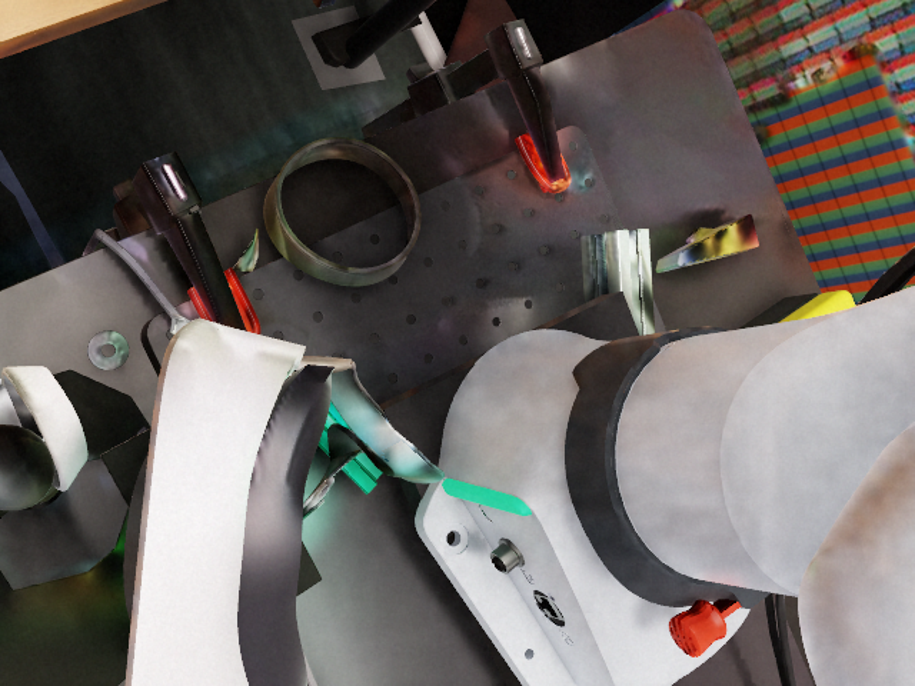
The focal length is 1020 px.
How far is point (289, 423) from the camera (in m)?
0.38
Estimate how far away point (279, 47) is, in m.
1.47
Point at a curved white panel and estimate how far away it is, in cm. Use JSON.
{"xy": [200, 489], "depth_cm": 32.6}
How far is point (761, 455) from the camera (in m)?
0.37
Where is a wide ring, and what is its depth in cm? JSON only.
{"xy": [279, 225], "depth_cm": 54.6}
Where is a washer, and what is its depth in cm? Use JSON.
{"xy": [99, 343], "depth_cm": 53.1}
